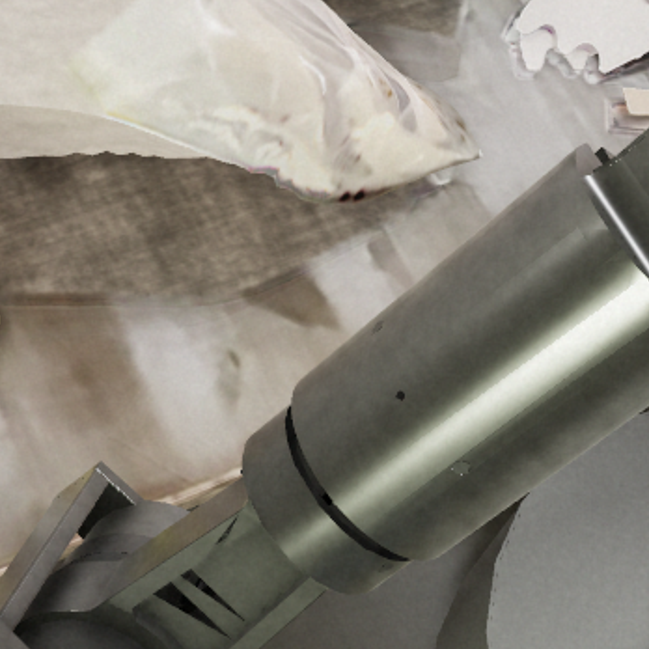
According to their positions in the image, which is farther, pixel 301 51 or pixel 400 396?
pixel 301 51

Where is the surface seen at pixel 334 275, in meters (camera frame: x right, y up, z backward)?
(0.006, 0.028, -0.915)

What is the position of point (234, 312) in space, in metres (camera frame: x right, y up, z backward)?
(-0.051, 0.007, -0.894)

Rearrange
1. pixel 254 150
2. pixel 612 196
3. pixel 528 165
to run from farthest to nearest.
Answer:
1. pixel 528 165
2. pixel 254 150
3. pixel 612 196

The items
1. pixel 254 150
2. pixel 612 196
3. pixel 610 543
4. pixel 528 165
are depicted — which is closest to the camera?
pixel 612 196

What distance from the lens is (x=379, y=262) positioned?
92.4 centimetres

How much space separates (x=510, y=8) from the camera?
40.35 inches

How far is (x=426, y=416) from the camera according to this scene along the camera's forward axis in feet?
1.547

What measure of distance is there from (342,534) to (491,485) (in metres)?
0.051

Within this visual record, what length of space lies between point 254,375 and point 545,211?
437 mm

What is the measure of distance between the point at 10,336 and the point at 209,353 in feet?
0.361

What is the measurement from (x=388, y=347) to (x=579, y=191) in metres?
0.075

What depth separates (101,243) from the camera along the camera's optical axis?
902mm

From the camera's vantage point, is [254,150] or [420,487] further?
[254,150]

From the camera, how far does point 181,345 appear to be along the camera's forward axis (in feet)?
2.885

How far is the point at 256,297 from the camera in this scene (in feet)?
2.955

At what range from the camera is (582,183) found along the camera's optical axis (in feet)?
1.476

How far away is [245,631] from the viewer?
1.792ft

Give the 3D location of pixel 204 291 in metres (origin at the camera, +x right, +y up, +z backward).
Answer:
(-0.068, 0.018, -0.897)

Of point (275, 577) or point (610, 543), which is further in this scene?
point (610, 543)

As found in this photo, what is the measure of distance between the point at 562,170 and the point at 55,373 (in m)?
0.458

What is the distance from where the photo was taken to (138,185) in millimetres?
923

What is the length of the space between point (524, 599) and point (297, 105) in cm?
69.5
